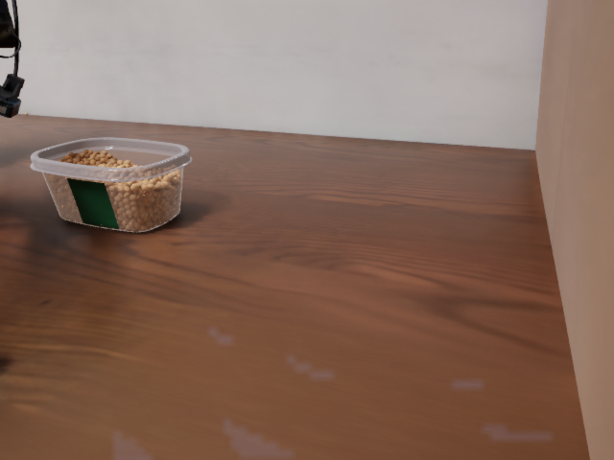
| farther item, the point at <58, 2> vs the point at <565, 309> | the point at <58, 2> |
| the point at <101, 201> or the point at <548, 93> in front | the point at <101, 201> |
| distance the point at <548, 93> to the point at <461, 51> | 24.2 centimetres |
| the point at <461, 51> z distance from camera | 87.0 centimetres |
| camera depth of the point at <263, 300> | 43.0 centimetres |
